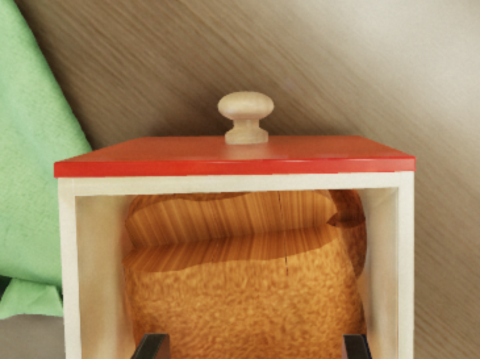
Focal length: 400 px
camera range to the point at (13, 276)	8.6 inches
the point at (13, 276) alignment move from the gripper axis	5.5 inches to the left, 0.7 inches down
